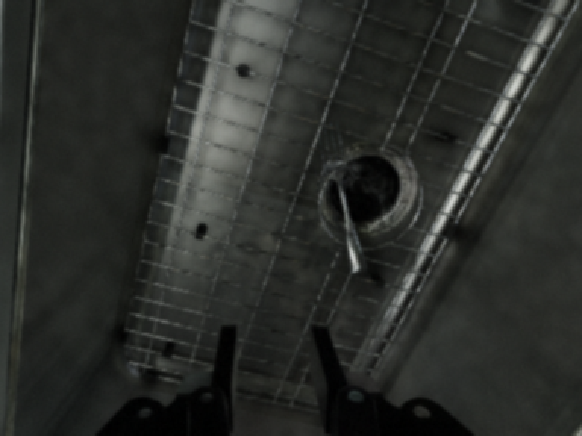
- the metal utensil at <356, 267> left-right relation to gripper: right
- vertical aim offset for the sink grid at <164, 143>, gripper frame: up 2.7 in
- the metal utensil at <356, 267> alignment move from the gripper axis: right 4.5 in; down 3.1 in
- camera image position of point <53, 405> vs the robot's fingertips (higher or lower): lower
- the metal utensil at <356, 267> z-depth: 16.7 in
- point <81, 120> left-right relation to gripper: left
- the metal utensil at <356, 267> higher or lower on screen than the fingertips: higher
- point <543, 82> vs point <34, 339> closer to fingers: point <34, 339>
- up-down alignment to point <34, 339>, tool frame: down 2.2 in
